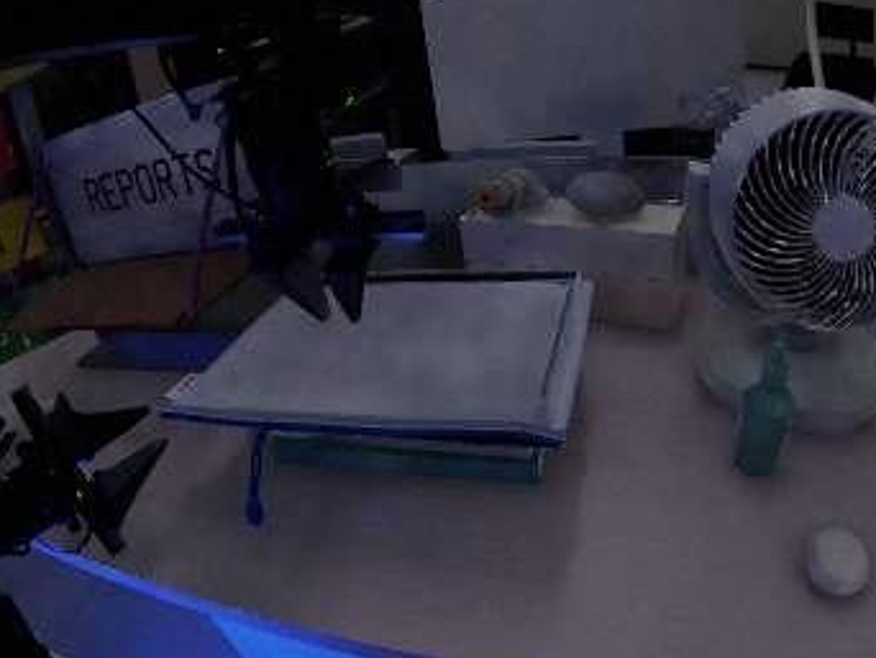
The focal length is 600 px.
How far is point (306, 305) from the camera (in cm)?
43.4
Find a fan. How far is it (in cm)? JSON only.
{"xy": [823, 224], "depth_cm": 38.2}
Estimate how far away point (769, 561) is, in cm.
38.4
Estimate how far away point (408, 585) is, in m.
0.413
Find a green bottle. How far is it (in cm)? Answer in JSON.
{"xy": [759, 400], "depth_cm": 41.5}
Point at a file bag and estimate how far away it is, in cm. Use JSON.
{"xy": [316, 385], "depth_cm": 44.0}
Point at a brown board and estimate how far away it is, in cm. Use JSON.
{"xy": [108, 285], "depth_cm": 64.1}
